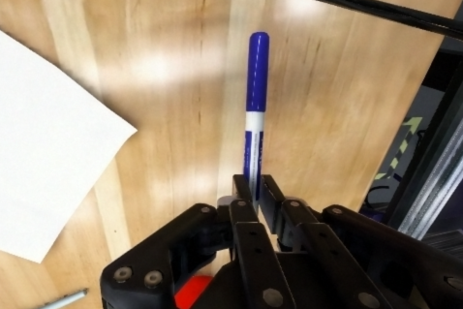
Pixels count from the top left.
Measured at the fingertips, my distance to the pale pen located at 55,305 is 13.1 in.
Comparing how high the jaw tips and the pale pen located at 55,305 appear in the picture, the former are higher.
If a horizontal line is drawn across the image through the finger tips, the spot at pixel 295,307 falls below it.
